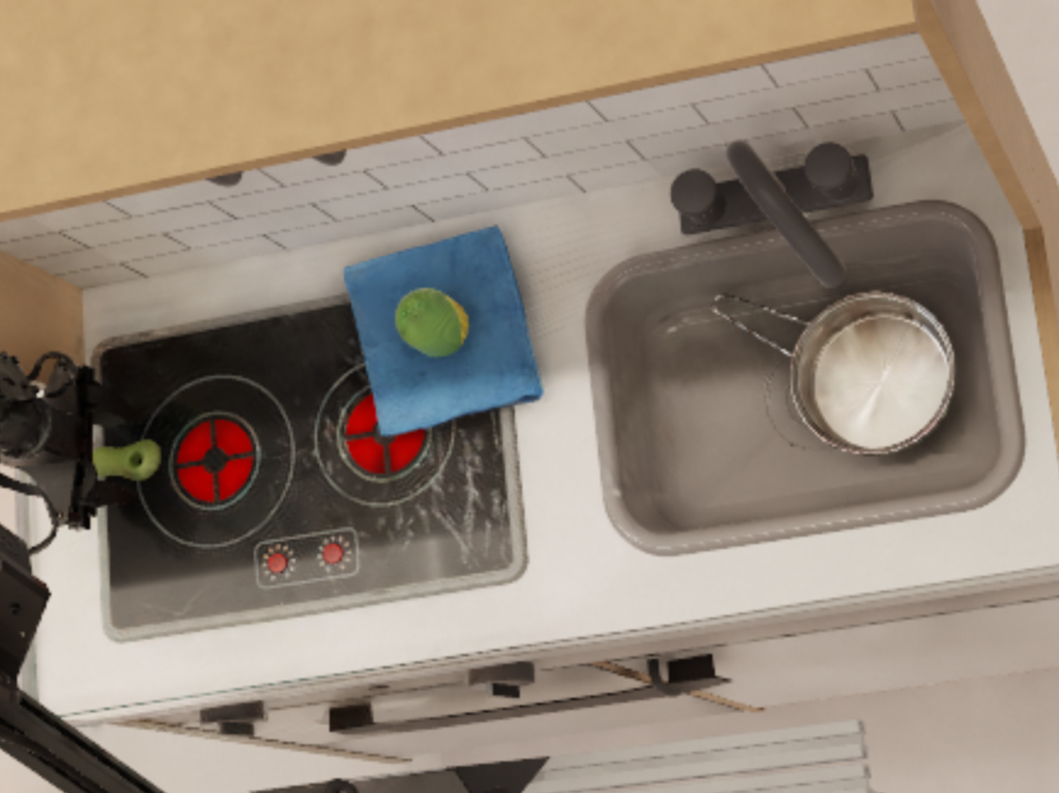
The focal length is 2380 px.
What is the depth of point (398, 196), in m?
1.408
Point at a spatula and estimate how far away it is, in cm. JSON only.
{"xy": [111, 464], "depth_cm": 146.9}
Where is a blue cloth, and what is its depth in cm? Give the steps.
Location: (489, 272)
Edges: (422, 246), (463, 415)
Size in the image = √((463 − 422)² + (415 − 246)²) = 174 px
Physical size ≈ 11.1 cm
Distance = focal length × physical size / size in the image = 2380 × 11.1 / 174 = 151.8 cm
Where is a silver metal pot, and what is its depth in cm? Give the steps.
Location: (886, 391)
Edges: (832, 303), (835, 448)
Size in the image = √((835 − 832)² + (448 − 303)²) = 145 px
Physical size ≈ 8.7 cm
Distance = focal length × physical size / size in the image = 2380 × 8.7 / 145 = 142.8 cm
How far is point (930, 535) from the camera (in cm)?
132.6
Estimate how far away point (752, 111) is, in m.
1.327
